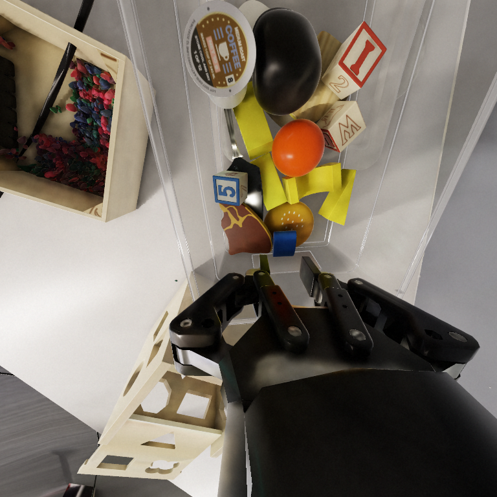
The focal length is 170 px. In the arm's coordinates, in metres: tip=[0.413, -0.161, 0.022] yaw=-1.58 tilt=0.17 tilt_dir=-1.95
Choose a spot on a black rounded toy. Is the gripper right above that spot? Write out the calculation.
Black rounded toy: at (290, 88)
Spot straight below the gripper: (268, 241)
Offset right in the image ≈ -0.001 m
Offset up in the image ≈ 0.145 m
Image right, in the arm's axes = (cos(yaw), sin(yaw)) = (cos(-1.58), sin(-1.58)) = (-0.009, -1.000)
Image up, in the arm's axes = (-sin(yaw), cos(yaw)) = (1.000, -0.009)
Move = offset right × image right + offset up × image up = -0.001 × (-0.009, -1.000) + 0.145 × (1.000, -0.009) = (0.145, 0.000) m
Goal = tip + move = (0.413, -0.161) + (0.145, 0.000) = (0.558, -0.161) m
Distance to move = √(0.145² + 0.000²) = 0.145 m
Lined up (within 0.02 m)? 0.145 ≥ 0.02, so no
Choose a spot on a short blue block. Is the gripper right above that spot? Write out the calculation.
Short blue block: at (284, 242)
Spot straight below the gripper: (268, 241)
Offset right in the image ≈ 0.018 m
Offset up in the image ≈ 0.001 m
Image right, in the arm's axes = (cos(yaw), sin(yaw)) = (cos(-1.58), sin(-1.58)) = (-0.009, -1.000)
Image up, in the arm's axes = (-sin(yaw), cos(yaw)) = (1.000, -0.009)
Move = offset right × image right + offset up × image up = 0.018 × (-0.009, -1.000) + 0.001 × (1.000, -0.009) = (0.001, -0.018) m
Goal = tip + move = (0.413, -0.161) + (0.001, -0.018) = (0.414, -0.179) m
Distance to move = √(0.001² + (-0.018)²) = 0.018 m
Lined up (within 0.02 m)? 0.018 < 0.02, so yes
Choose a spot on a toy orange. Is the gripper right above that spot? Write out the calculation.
Toy orange: at (292, 145)
Spot straight below the gripper: (268, 241)
Offset right in the image ≈ 0.008 m
Offset up in the image ≈ 0.106 m
Image right, in the arm's axes = (cos(yaw), sin(yaw)) = (cos(-1.58), sin(-1.58)) = (-0.009, -1.000)
Image up, in the arm's axes = (-sin(yaw), cos(yaw)) = (1.000, -0.009)
Move = offset right × image right + offset up × image up = 0.008 × (-0.009, -1.000) + 0.106 × (1.000, -0.009) = (0.106, -0.009) m
Goal = tip + move = (0.413, -0.161) + (0.106, -0.009) = (0.519, -0.170) m
Distance to move = √(0.106² + (-0.009)²) = 0.106 m
Lined up (within 0.02 m)? 0.106 ≥ 0.02, so no
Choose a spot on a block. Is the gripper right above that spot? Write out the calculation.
Block: at (345, 72)
Spot straight below the gripper: (268, 241)
Offset right in the image ≈ 0.048 m
Offset up in the image ≈ 0.161 m
Image right, in the arm's axes = (cos(yaw), sin(yaw)) = (cos(-1.58), sin(-1.58)) = (-0.009, -1.000)
Image up, in the arm's axes = (-sin(yaw), cos(yaw)) = (1.000, -0.009)
Move = offset right × image right + offset up × image up = 0.048 × (-0.009, -1.000) + 0.161 × (1.000, -0.009) = (0.161, -0.049) m
Goal = tip + move = (0.413, -0.161) + (0.161, -0.049) = (0.574, -0.210) m
Distance to move = √(0.161² + (-0.049)²) = 0.168 m
Lined up (within 0.02 m)? 0.168 ≥ 0.02, so no
